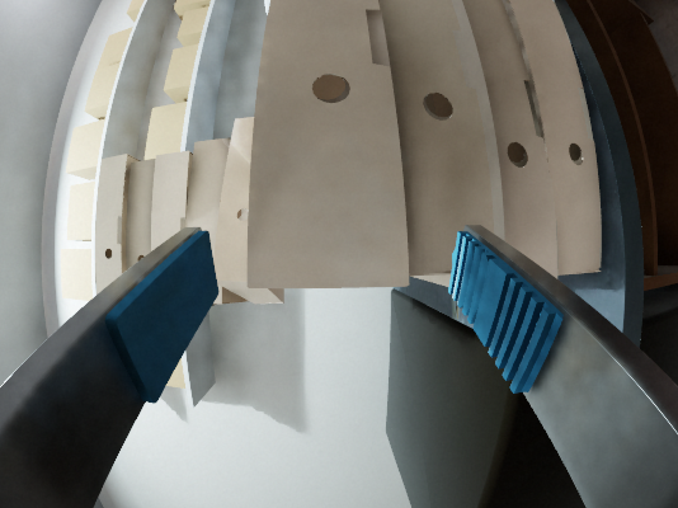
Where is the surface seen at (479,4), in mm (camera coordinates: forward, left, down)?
(151, -107, -185)

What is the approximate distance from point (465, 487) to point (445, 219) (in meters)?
0.517

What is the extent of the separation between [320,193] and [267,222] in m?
0.023

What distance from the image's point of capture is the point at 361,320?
1.144m

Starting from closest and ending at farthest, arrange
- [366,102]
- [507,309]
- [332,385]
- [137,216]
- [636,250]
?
1. [507,309]
2. [366,102]
3. [636,250]
4. [137,216]
5. [332,385]

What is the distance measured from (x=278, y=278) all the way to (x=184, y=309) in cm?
4.4

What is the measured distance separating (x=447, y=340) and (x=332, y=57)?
1.781 ft

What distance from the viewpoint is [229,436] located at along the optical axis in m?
1.119

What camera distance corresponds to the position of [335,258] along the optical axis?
0.353 feet

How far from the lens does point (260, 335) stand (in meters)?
1.127

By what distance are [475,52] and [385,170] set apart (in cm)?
10.7

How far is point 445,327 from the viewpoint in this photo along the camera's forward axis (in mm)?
559

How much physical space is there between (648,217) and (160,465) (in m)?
2.111

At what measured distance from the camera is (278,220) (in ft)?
0.354

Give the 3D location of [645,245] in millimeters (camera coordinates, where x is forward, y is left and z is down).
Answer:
(401, -659, -12)

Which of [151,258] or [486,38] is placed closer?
[151,258]

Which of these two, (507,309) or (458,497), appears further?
(458,497)

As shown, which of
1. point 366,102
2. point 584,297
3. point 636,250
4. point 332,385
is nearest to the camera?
point 366,102

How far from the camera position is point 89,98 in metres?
0.880

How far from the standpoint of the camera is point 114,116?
2.937ft

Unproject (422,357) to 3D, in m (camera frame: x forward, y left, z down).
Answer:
(0.692, -0.206, 0.256)

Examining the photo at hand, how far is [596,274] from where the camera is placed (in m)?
0.169

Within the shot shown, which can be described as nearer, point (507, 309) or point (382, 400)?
point (507, 309)
